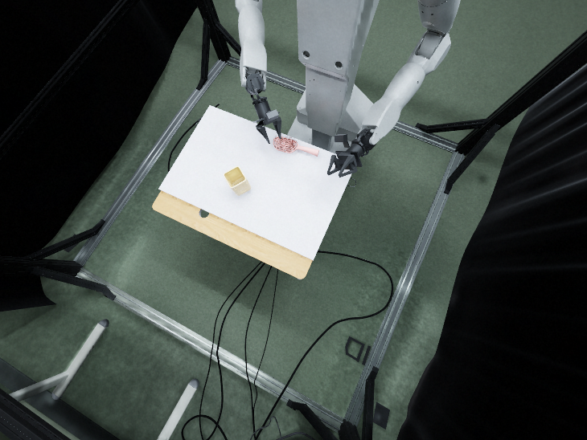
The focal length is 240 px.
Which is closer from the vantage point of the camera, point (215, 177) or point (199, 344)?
point (215, 177)

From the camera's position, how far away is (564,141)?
1.260 m

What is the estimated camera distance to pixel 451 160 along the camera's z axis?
1.728m

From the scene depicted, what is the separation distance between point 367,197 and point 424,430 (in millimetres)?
1353

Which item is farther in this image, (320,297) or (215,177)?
(320,297)

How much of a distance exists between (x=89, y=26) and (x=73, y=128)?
60.2cm

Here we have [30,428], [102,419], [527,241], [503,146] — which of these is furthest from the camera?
[503,146]

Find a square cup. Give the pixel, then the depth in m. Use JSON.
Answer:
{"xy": [239, 178], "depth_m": 1.102}

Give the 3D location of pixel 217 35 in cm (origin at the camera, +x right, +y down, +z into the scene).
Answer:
(-57.9, -140.3, 182.3)

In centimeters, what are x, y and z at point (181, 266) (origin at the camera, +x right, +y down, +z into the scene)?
(-79.1, 33.0, 166.2)

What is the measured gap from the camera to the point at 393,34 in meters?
2.050

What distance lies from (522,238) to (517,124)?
3.795ft

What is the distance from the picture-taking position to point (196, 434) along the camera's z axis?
4.626 ft

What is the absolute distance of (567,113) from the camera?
1.368 metres

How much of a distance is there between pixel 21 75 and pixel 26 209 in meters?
0.759

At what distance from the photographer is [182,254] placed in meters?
1.682

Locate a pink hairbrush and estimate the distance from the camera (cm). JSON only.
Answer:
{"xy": [288, 142], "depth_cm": 113.1}

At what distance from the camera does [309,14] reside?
695 millimetres

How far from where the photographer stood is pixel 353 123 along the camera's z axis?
1.410 metres
